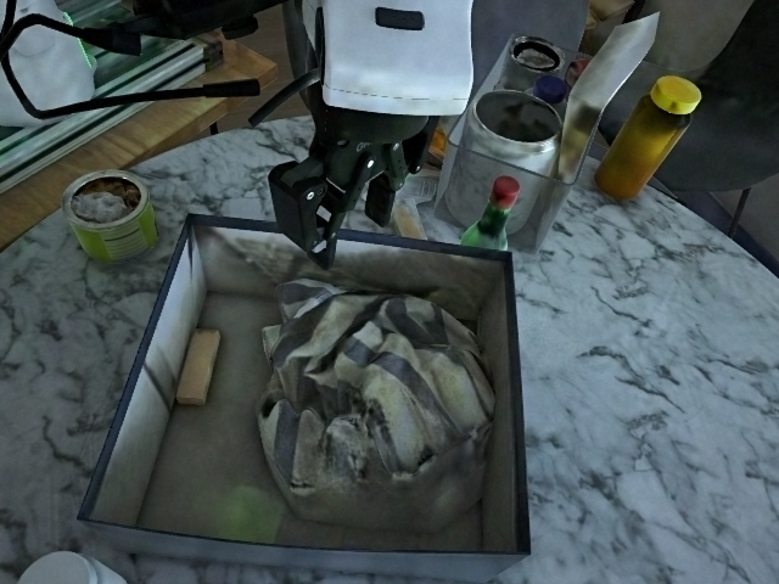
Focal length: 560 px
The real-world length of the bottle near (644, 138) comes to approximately 0.135 metres.
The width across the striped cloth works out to 0.210 metres.
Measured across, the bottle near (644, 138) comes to 0.065 metres.
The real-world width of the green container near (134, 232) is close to 0.086 metres.
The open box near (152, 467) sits 0.500 metres from the camera.
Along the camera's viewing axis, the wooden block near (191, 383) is 0.534 metres out.
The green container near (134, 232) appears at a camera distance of 0.599 metres.
